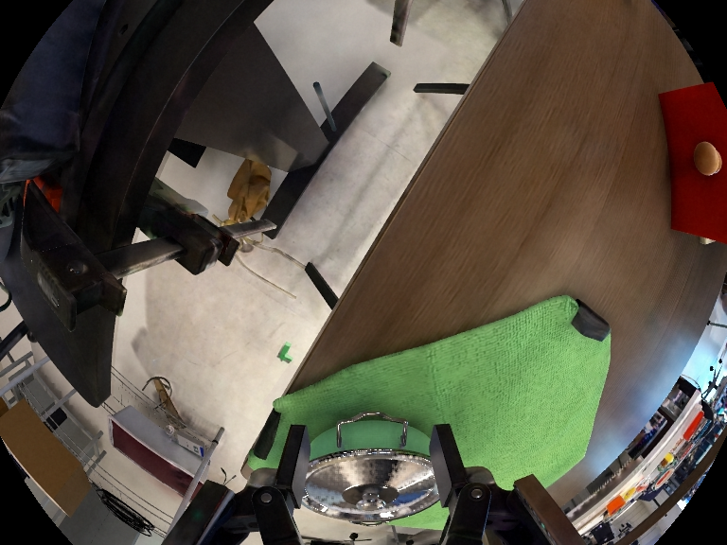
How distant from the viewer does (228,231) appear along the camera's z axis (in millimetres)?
201

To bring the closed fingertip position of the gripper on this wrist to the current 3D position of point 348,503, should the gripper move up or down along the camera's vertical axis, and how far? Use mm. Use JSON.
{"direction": "down", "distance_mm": 68}

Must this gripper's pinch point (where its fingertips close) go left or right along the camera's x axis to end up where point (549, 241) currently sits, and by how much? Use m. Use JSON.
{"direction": "right", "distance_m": 0.099}

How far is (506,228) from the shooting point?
124 millimetres

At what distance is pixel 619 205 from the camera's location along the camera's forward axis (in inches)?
4.69

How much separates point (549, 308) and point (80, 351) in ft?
0.994

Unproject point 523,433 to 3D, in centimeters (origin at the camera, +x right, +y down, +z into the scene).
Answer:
(12.4, 12.5, 16.1)

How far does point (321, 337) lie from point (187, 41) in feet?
0.518

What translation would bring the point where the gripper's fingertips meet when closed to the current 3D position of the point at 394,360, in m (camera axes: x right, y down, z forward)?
(0.013, -0.033, 0.018)

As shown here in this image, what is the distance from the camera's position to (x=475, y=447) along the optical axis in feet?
0.533

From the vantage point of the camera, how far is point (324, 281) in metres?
0.761

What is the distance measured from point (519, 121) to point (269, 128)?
343 millimetres

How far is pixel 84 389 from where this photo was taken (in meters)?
0.120

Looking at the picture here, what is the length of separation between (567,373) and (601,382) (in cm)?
5.5

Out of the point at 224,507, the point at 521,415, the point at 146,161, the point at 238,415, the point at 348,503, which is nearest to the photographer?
the point at 224,507

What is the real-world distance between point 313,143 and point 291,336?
24.97 inches

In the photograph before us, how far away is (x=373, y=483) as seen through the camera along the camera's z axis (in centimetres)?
12.3

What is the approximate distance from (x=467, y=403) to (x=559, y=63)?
8.53 inches

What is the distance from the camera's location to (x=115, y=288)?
2.94 inches

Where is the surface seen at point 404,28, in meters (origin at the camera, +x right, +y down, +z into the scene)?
(0.042, -0.250, 0.201)

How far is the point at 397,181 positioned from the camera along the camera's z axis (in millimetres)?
792

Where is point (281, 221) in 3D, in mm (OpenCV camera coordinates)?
(-240, -149, 772)

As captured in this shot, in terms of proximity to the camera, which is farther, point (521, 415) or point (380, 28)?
point (380, 28)

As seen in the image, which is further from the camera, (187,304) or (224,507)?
(187,304)

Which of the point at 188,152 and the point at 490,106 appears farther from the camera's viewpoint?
the point at 188,152

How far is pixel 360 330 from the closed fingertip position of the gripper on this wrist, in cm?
5.3

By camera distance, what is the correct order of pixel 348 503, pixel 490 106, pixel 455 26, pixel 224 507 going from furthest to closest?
pixel 455 26, pixel 348 503, pixel 490 106, pixel 224 507
